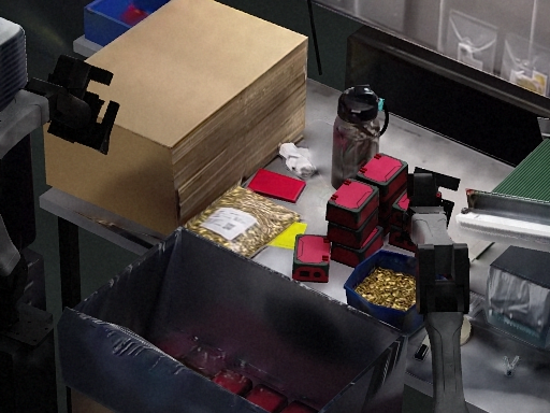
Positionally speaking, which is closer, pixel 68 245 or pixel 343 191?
pixel 343 191

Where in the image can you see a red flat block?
[287, 184]

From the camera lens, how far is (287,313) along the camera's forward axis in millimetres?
3935

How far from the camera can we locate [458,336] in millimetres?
3549

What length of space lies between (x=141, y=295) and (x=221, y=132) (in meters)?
0.39

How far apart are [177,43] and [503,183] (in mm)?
779

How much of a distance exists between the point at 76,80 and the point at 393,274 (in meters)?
0.73

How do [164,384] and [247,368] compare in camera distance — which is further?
[247,368]

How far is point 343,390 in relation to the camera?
11.926ft

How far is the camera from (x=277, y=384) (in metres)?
3.96

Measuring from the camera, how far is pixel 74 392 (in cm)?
390.2

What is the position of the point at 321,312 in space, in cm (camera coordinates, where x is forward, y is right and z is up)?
(387.2, 9.0, -20.4)

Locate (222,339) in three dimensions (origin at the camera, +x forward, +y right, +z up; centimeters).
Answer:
(407.0, -10.6, -26.9)

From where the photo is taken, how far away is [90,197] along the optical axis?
13.804 ft

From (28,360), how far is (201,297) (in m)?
0.39

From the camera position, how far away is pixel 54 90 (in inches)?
148.29

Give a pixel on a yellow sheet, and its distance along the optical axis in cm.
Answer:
(286, 242), 412.9 cm

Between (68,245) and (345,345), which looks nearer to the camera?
(345,345)

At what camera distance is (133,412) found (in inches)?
149.19
